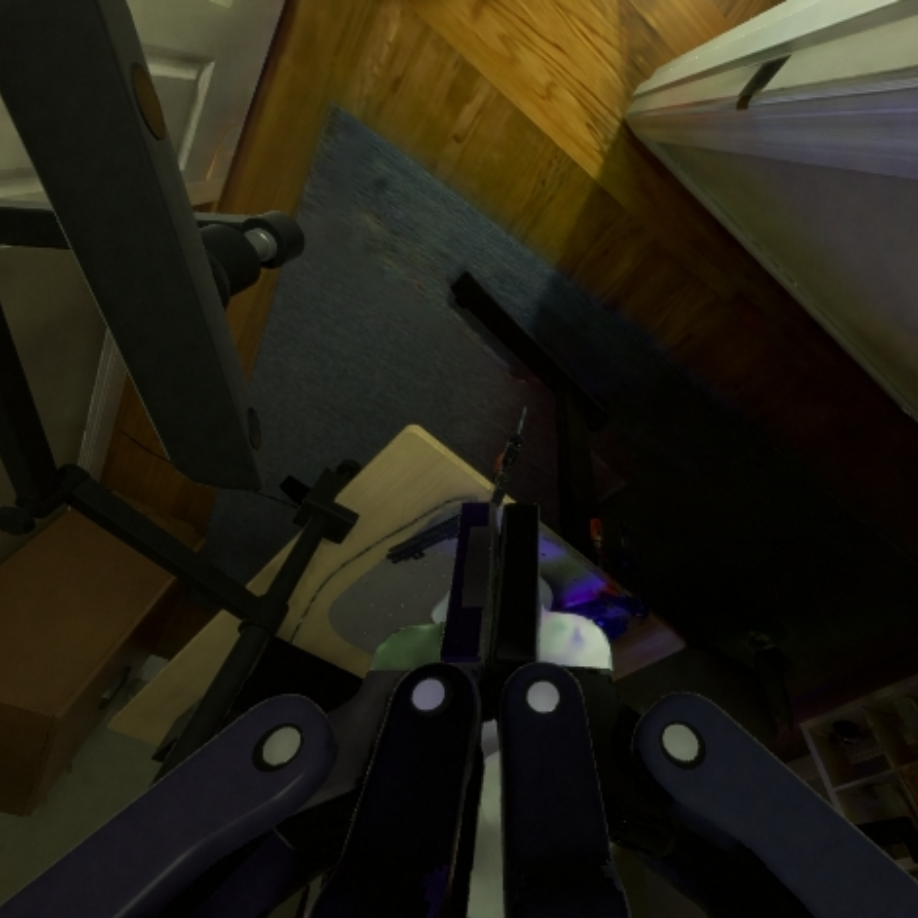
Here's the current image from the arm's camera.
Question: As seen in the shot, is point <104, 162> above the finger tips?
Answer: Yes.

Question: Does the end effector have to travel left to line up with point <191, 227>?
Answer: yes

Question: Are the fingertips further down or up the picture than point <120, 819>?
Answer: The fingertips are further up in the picture.

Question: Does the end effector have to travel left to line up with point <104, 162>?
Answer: yes

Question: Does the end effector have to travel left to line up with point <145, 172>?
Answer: yes

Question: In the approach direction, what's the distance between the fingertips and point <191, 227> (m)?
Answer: Roughly 0.115 meters ahead of the tips.

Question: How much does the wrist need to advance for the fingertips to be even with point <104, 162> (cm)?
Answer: 9.3 centimeters along the approach axis.

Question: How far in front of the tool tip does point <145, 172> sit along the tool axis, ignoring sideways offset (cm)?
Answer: I'd say 9.5 centimeters.

